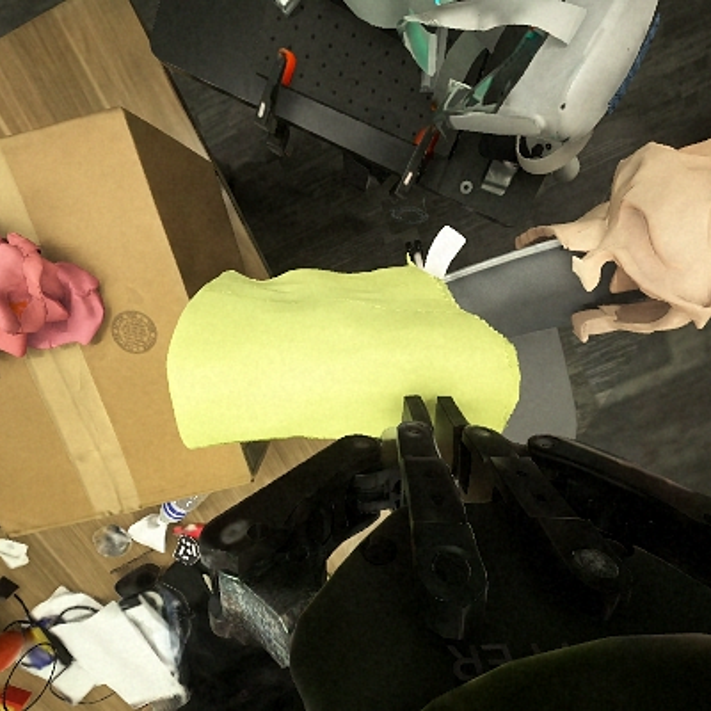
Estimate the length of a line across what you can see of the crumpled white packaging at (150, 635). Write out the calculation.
Actual span ≈ 28.3 cm
Endpoints: (130, 593), (183, 705)
Apparent span = sqrt((183 - 130)^2 + (705 - 593)^2) = 124 px
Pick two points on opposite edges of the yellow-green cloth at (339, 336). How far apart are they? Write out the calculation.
Actual span ≈ 14.5 cm
Endpoints: (170, 345), (492, 328)
Apparent span = sqrt((492 - 170)^2 + (345 - 328)^2) = 322 px
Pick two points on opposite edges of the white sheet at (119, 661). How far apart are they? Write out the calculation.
Actual span ≈ 24.4 cm
Endpoints: (86, 620), (152, 701)
Apparent span = sqrt((152 - 86)^2 + (701 - 620)^2) = 104 px
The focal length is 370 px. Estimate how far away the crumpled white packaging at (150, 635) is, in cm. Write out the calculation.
Distance from the camera = focal length * actual span / apparent span = 370 * 28.3 / 124 = 84.4 cm
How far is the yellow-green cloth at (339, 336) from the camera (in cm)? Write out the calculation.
Distance from the camera = focal length * actual span / apparent span = 370 * 14.5 / 322 = 16.7 cm
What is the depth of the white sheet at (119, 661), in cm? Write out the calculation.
Distance from the camera = focal length * actual span / apparent span = 370 * 24.4 / 104 = 86.8 cm
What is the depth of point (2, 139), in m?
0.39
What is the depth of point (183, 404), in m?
0.16
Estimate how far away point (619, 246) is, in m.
0.33
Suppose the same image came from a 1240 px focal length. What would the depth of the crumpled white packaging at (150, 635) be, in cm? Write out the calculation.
Distance from the camera = focal length * actual span / apparent span = 1240 * 28.3 / 124 = 283.0 cm
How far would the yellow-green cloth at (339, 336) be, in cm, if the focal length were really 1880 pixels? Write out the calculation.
Distance from the camera = focal length * actual span / apparent span = 1880 * 14.5 / 322 = 84.7 cm
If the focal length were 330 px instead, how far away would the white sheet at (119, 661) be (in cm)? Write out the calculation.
Distance from the camera = focal length * actual span / apparent span = 330 * 24.4 / 104 = 77.4 cm
